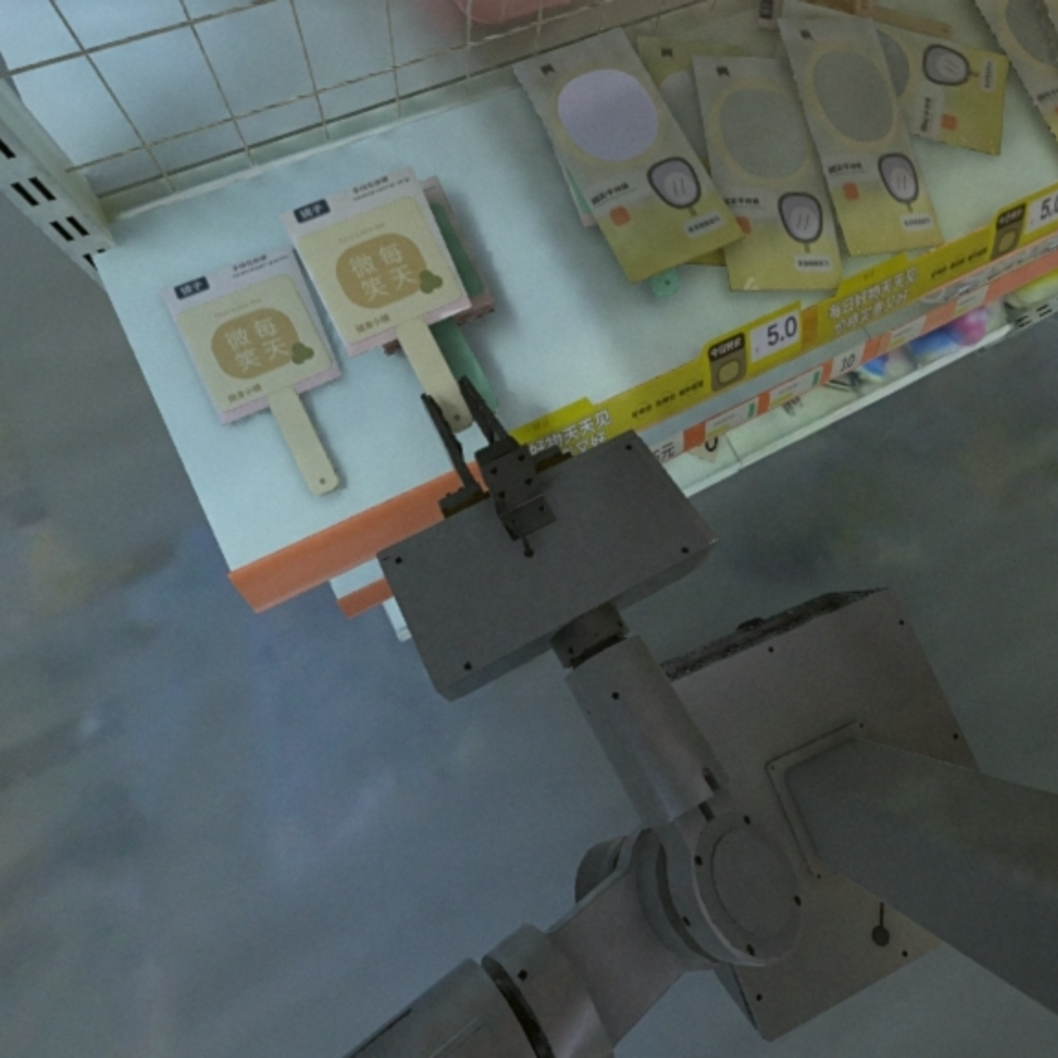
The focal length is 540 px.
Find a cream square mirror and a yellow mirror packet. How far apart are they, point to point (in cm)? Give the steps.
Cream square mirror: pixel (397, 259), depth ≈ 37.3 cm
Yellow mirror packet: pixel (945, 101), depth ≈ 50.1 cm
Offset across the image ≈ 52.8 cm
Depth offset = 50.1 - 37.3 = 12.8 cm
Straight-line distance = sqrt(offset across the image^2 + depth offset^2) = sqrt(52.8^2 + 12.8^2) = 54.3 cm
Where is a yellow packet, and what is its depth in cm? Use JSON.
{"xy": [645, 219], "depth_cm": 43.5}
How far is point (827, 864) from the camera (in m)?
0.807
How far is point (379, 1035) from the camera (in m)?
0.200
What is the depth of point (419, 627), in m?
0.272
